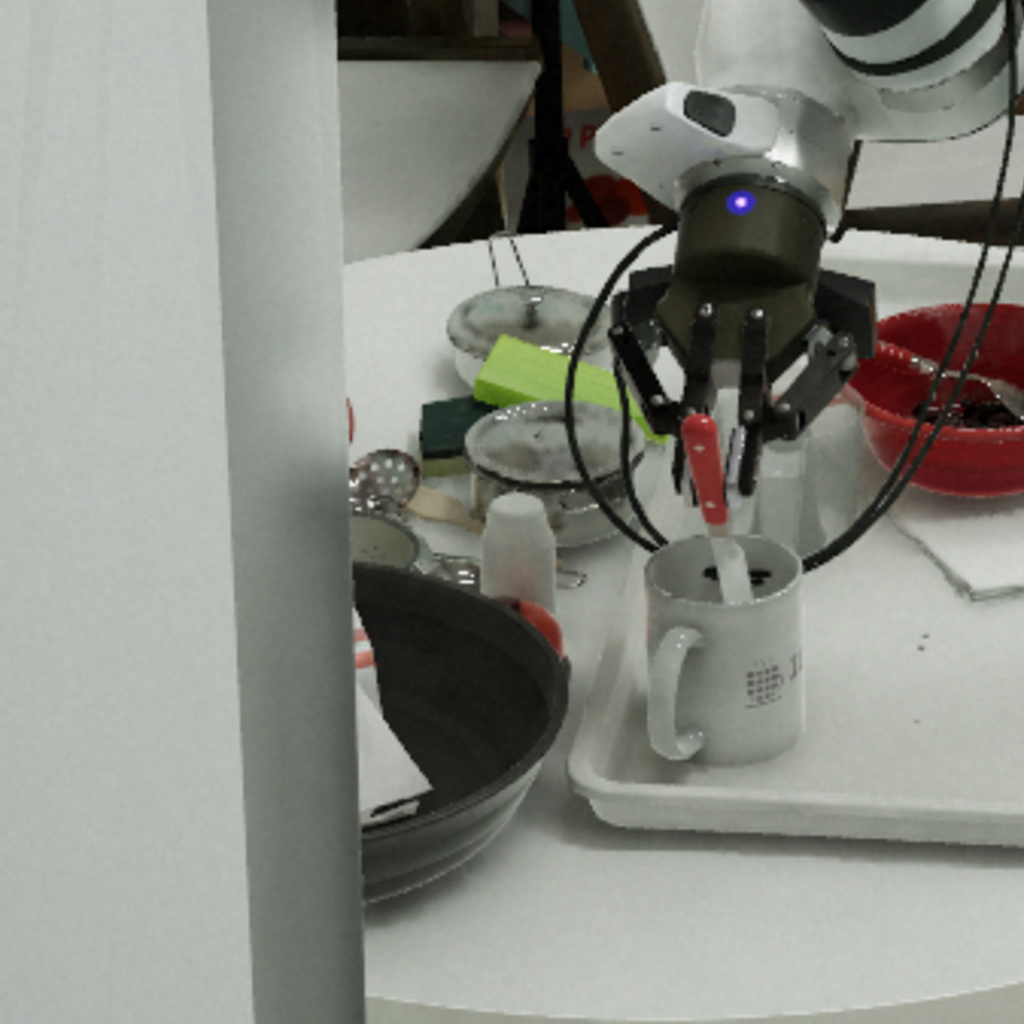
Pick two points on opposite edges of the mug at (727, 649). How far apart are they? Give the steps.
True size: about 7.9 cm
Opposite edges: (647, 652), (802, 648)
Apparent size = sqrt((802 - 647)^2 + (652 - 648)^2) = 155 px
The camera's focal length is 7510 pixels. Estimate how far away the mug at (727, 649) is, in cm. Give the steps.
Distance from the camera = focal length * true size / apparent size = 7510 * 7.9 / 155 = 382.8 cm
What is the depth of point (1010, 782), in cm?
386.1
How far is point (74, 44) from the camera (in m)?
1.840
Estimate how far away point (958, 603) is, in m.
4.038
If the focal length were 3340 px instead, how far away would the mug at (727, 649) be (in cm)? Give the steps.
Distance from the camera = focal length * true size / apparent size = 3340 * 7.9 / 155 = 170.2 cm
